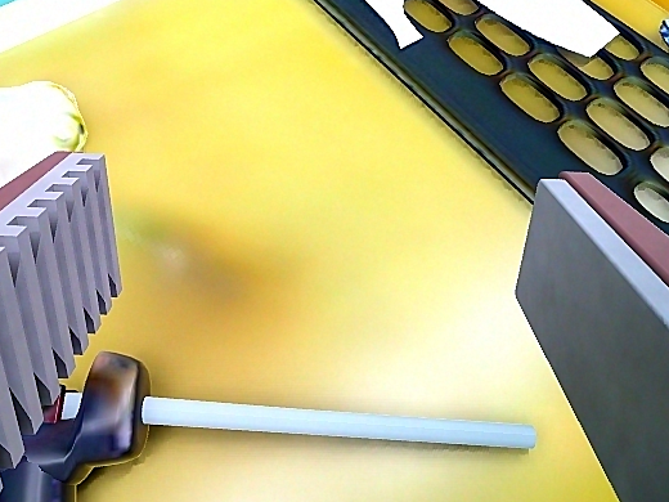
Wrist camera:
Moving straight along its axis, the tool tip reaches the level of the black slotted tray located at <510, 144> after 197 millimeters.
According to the wrist camera, the surface at <438, 424> sits relative to the claw's center line at 123 millimeters down.
The TCP must translate sideways to align with the black slotted tray located at <510, 144>, by 87 millimeters to the right.
Ignoring sideways offset, the surface at <438, 424> is ahead of the fingertips along the gripper's pointing direction by 86 millimeters.
From the wrist cam's viewpoint, getting the tool on the surface at <239, 393> means going down.
Ignoring sideways offset, the surface at <239, 393> is ahead of the fingertips along the gripper's pointing direction by 101 millimeters.
Aligning the TCP with the surface at <239, 393> requires a shift to the left.
